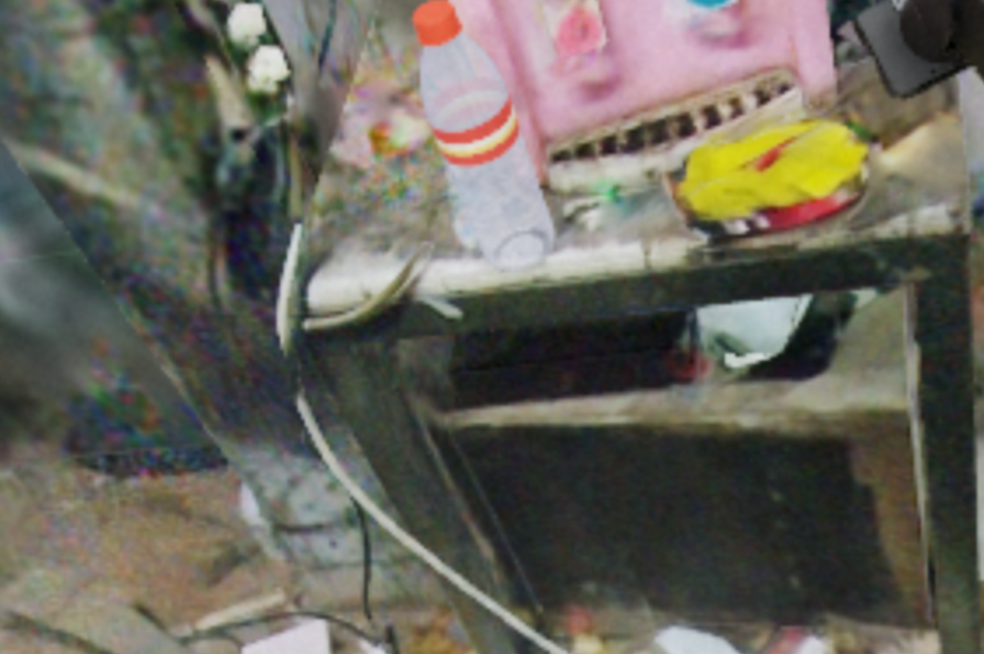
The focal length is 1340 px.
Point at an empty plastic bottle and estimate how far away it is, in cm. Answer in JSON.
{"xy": [477, 99], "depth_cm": 94.2}
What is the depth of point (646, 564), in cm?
156.7
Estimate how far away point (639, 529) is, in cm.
151.1
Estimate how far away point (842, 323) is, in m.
1.351
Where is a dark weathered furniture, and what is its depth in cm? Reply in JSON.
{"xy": [670, 484], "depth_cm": 142.9}
